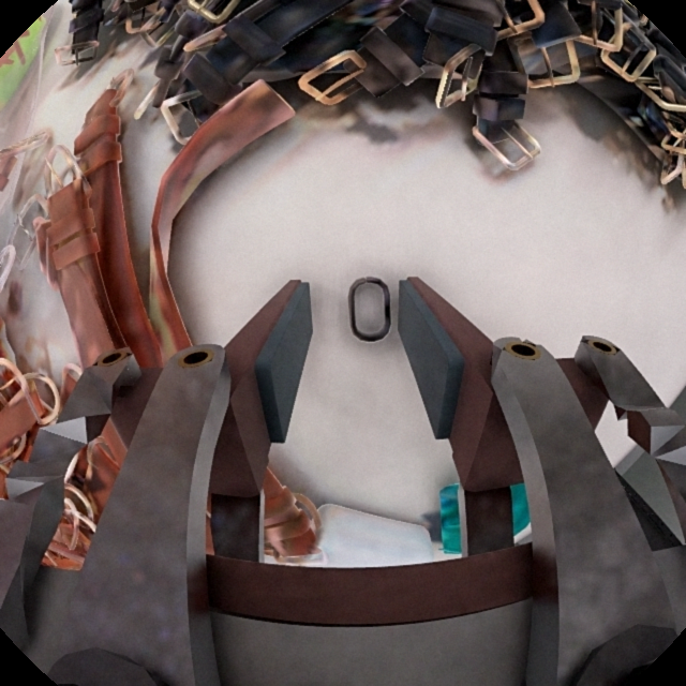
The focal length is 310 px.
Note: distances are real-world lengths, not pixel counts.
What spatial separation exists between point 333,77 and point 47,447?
0.146 m

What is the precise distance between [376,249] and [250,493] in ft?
0.318

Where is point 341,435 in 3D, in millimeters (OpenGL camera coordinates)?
(-1, -43, -140)

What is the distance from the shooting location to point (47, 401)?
0.479 ft

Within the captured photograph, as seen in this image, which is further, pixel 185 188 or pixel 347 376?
pixel 347 376

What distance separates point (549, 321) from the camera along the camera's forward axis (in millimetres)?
121

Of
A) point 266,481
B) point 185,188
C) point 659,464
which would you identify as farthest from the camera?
point 266,481

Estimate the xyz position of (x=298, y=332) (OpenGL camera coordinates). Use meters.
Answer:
(-0.012, 0.003, -0.082)

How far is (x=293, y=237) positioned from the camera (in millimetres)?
115

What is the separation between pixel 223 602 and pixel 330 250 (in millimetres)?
115

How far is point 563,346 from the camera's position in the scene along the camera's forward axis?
124 millimetres

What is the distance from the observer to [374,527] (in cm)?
14.1

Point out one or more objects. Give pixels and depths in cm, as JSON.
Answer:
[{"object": "black strap", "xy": [218, 19], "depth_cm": 5.8}, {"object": "brown strap", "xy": [92, 319], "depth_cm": 9.5}]

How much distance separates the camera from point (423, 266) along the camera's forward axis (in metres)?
0.117

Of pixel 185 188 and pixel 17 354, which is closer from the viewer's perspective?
pixel 185 188

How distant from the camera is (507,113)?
80mm

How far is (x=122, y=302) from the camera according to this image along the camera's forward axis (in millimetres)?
110

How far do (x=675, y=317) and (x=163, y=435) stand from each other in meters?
0.254
